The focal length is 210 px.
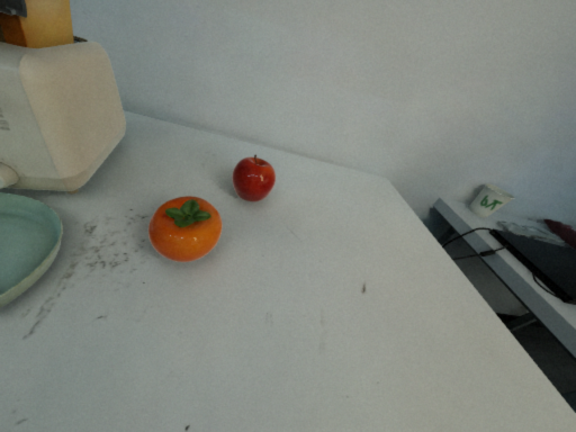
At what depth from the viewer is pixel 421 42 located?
1.547 ft

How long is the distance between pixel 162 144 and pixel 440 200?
0.874 metres

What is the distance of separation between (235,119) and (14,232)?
1.547 feet

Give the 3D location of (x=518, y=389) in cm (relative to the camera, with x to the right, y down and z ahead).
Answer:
(28.0, 21.1, 25.2)

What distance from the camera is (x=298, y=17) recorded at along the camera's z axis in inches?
17.44

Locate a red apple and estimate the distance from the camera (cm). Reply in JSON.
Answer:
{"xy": [253, 170], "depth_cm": 34.1}

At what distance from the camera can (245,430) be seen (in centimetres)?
16.5

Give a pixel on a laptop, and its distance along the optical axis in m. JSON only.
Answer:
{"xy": [543, 266], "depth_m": 0.519}

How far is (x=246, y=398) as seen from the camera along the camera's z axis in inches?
7.06

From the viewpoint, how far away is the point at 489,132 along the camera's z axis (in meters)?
0.601

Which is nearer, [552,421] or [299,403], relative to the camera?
[299,403]

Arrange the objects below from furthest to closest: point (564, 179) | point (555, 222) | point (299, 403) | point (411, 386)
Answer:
1. point (555, 222)
2. point (564, 179)
3. point (411, 386)
4. point (299, 403)

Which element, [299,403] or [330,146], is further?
[330,146]

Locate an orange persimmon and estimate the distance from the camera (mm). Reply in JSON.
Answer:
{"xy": [188, 241], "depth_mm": 223}

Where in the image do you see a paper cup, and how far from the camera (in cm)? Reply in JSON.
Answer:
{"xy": [485, 203], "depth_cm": 67.9}

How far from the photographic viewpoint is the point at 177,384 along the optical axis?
0.174 metres

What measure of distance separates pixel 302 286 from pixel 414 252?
266 millimetres

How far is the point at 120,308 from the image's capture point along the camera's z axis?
0.671 ft

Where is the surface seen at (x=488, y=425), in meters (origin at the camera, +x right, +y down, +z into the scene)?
(0.207, 0.216, 0.214)

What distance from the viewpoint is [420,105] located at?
1.817 ft

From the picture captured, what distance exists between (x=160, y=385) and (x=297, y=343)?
5.01 inches
